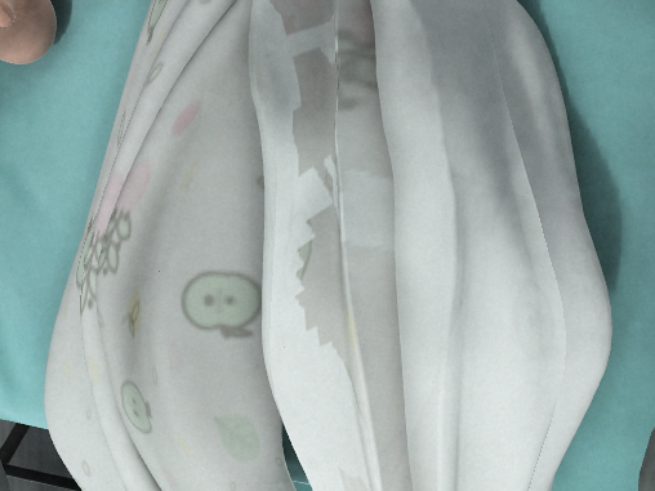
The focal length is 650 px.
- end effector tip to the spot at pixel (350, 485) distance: 0.094 m
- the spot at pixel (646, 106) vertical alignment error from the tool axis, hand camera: 0.028 m up
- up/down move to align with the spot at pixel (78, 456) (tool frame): 0.089 m down
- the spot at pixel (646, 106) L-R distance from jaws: 0.088 m right
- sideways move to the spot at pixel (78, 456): 0.077 m left
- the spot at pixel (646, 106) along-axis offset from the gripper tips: 0.101 m
